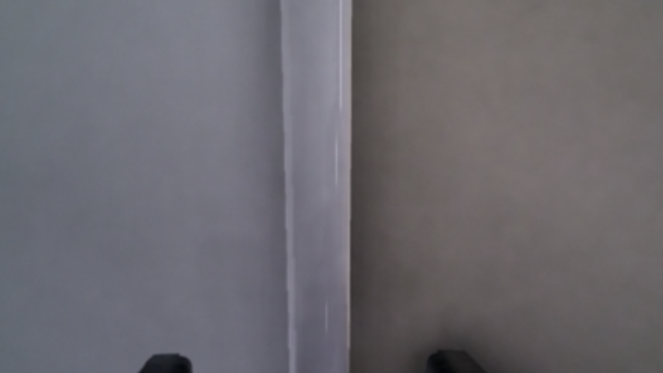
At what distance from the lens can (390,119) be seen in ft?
0.41

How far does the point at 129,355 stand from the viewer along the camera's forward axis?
18.0 cm

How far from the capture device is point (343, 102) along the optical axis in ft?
0.35

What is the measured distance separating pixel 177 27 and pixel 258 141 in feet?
0.08

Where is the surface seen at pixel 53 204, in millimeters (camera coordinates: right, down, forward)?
(-60, 4, 181)

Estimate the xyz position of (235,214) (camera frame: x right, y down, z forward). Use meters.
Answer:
(-0.016, 0.005, 0.146)

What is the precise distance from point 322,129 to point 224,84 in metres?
0.04

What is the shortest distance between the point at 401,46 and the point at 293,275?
0.04m

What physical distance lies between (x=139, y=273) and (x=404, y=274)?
0.205ft

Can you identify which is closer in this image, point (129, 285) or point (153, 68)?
point (153, 68)

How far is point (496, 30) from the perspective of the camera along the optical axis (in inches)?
4.30

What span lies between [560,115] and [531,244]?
19 millimetres

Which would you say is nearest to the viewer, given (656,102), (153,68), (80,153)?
(656,102)

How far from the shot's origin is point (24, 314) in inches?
8.00

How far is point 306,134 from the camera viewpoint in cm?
11.0

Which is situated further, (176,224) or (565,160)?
(176,224)

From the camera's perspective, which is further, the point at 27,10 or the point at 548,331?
the point at 27,10

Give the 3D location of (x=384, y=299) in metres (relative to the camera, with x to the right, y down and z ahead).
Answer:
(0.008, 0.018, 0.135)

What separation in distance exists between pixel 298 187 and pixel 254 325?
46mm

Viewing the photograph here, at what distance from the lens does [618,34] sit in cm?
10.0

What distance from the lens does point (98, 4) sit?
0.15 m

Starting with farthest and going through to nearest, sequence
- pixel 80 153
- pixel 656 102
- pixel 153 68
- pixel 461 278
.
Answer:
pixel 80 153 → pixel 153 68 → pixel 461 278 → pixel 656 102

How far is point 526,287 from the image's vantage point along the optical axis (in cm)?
11.8
